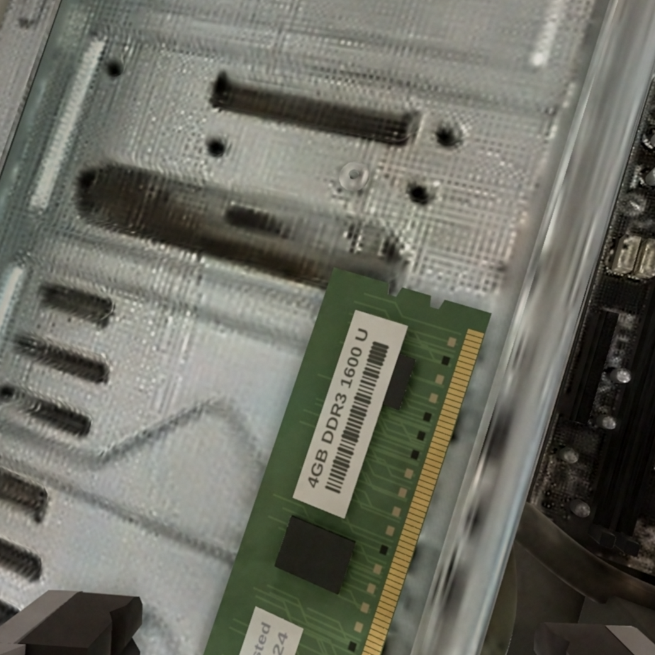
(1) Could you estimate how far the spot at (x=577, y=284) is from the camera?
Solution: Estimated at 3.0 inches.
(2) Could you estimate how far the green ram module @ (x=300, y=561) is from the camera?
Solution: Estimated at 3.2 inches.
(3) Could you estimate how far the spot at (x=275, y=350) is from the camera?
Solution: Estimated at 3.6 inches.
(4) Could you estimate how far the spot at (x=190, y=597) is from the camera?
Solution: Estimated at 3.5 inches.
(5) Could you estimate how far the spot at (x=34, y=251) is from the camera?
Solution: Estimated at 4.2 inches.
